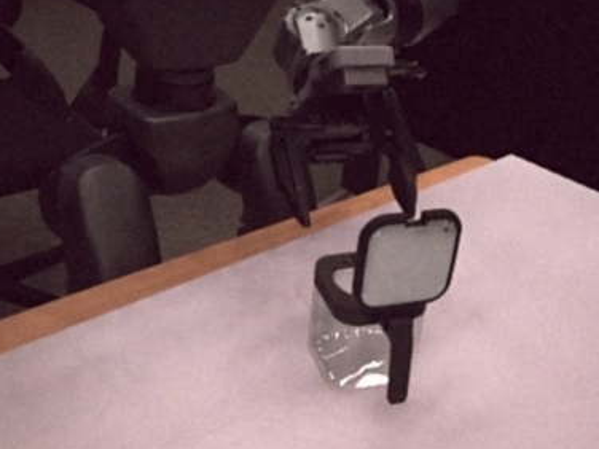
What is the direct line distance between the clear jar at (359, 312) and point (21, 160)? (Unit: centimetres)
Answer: About 95.2 centimetres
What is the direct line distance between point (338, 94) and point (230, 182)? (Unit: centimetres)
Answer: About 38.1 centimetres
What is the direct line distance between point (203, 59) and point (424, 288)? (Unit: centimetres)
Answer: About 39.7 centimetres
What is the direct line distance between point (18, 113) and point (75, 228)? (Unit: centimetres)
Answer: About 80.4 centimetres
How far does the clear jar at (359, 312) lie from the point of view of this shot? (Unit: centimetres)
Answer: About 52.6 centimetres
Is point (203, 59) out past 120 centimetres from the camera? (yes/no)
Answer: No
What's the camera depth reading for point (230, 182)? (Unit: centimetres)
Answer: About 95.7 centimetres
